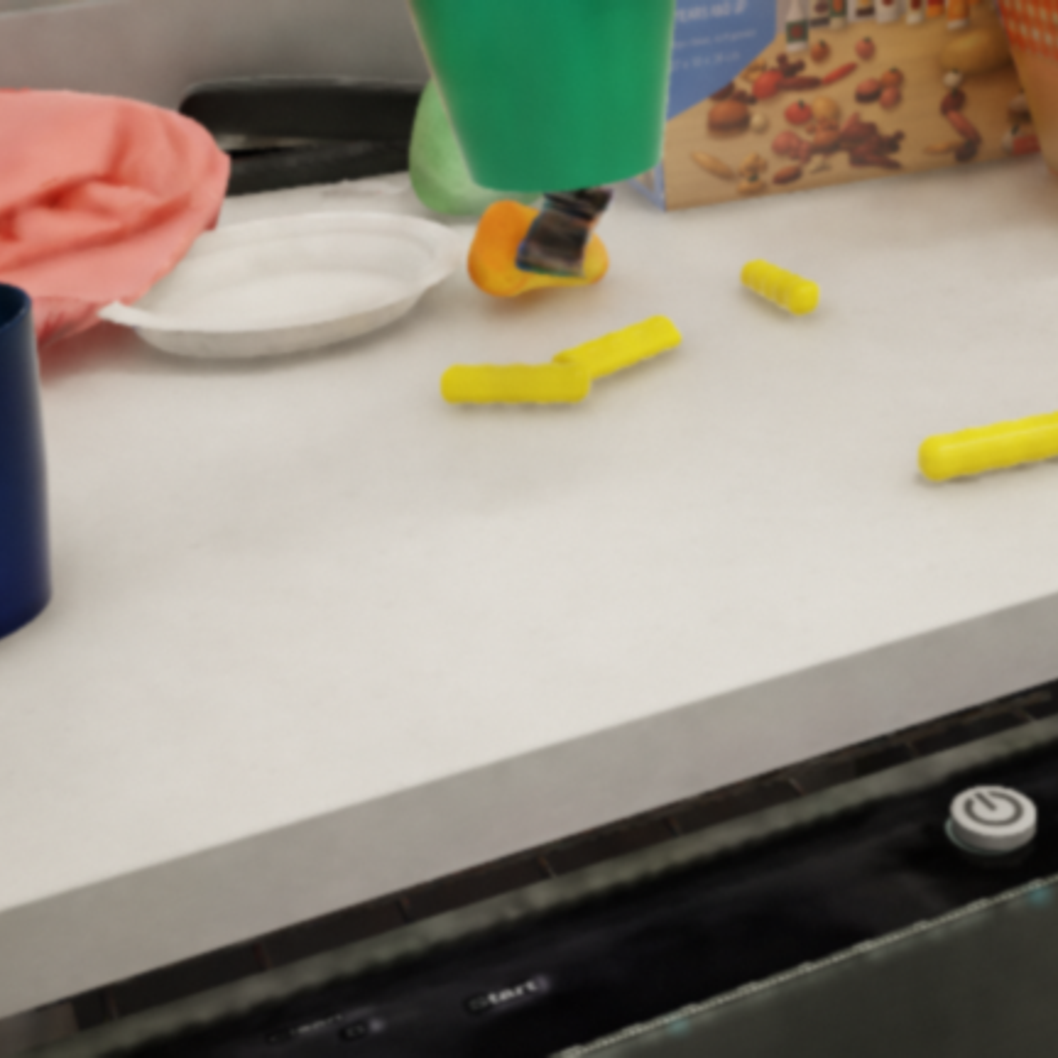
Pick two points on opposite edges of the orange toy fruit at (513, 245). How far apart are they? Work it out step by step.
Actual size ≈ 5.1 cm
Edge pixels: (467, 252), (594, 234)
Size in pixels = sqrt((594 - 467)^2 + (252 - 234)^2) = 128 px
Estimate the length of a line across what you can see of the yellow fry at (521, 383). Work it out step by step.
Actual size ≈ 5.1 cm
Edge pixels: (441, 383), (589, 383)
Size in pixels = 589 - 441 = 148 px
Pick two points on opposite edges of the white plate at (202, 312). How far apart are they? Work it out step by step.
Actual size ≈ 14.0 cm
Edge pixels: (98, 311), (462, 259)
Size in pixels = sqrt((462 - 98)^2 + (311 - 259)^2) = 368 px
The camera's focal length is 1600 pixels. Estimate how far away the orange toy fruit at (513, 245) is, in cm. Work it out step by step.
Depth = focal length * actual size / size in pixels = 1600 * 5.1 / 128 = 63.7 cm
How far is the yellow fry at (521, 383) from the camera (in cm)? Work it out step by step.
Depth = focal length * actual size / size in pixels = 1600 * 5.1 / 148 = 55.1 cm
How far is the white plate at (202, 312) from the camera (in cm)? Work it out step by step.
Depth = focal length * actual size / size in pixels = 1600 * 14.0 / 368 = 60.9 cm
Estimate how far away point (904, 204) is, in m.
0.72
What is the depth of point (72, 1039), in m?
0.37
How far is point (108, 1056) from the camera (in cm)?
36.2
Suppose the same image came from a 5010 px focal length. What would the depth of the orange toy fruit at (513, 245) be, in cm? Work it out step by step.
Depth = focal length * actual size / size in pixels = 5010 * 5.1 / 128 = 199.6 cm
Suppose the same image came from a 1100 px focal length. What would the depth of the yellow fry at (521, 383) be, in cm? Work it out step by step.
Depth = focal length * actual size / size in pixels = 1100 * 5.1 / 148 = 37.9 cm
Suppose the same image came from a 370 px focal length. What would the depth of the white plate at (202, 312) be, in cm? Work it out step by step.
Depth = focal length * actual size / size in pixels = 370 * 14.0 / 368 = 14.1 cm
